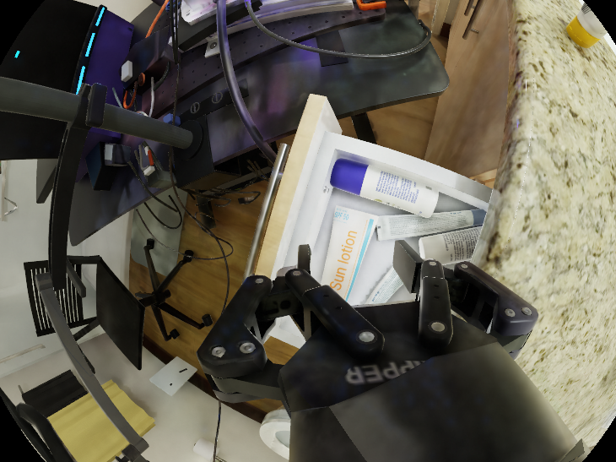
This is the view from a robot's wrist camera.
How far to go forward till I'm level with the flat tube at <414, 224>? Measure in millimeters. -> 95 mm
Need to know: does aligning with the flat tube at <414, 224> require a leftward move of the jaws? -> No
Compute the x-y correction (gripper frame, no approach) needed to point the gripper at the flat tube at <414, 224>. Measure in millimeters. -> 93 mm right; 12 mm down
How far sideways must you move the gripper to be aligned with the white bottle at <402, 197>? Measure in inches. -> 2.7 in right
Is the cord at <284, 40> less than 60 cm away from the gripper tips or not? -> Yes
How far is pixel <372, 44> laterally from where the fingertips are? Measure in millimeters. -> 57 mm right
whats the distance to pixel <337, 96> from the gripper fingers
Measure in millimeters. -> 213 mm
